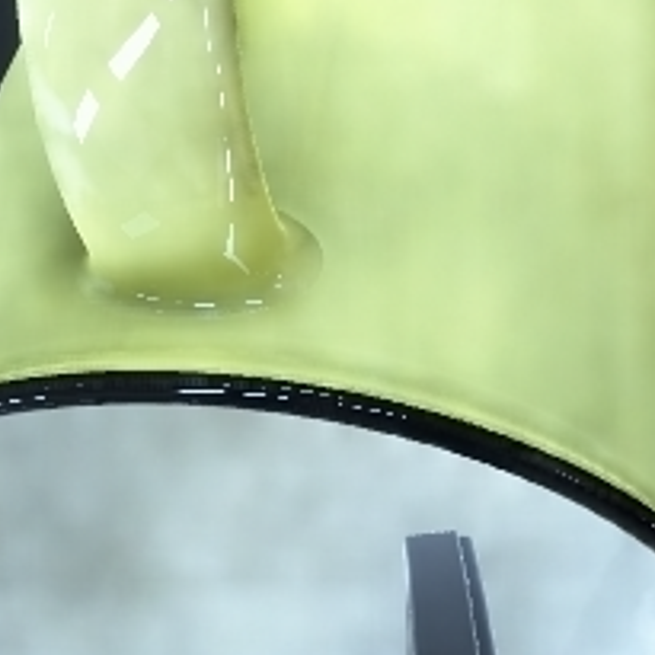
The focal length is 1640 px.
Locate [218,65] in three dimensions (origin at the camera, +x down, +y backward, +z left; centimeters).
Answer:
(-1.9, -11.7, 0.8)

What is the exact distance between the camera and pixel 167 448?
0.711 ft

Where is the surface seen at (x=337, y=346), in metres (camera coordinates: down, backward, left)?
(0.002, -0.129, -0.001)

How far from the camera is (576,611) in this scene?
19.1 cm

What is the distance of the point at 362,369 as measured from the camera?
12.8 cm

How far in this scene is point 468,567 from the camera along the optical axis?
0.515 feet

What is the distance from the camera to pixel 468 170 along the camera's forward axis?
14.4 cm

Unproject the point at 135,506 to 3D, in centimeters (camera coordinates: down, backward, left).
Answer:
(2.3, -21.0, 2.4)

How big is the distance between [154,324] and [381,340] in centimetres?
1.8

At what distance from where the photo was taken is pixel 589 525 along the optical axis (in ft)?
0.65

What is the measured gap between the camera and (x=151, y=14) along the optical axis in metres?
0.12

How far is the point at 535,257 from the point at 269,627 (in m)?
0.08

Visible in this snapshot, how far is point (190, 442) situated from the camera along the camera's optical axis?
21.9cm

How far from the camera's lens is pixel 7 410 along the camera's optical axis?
12.6cm
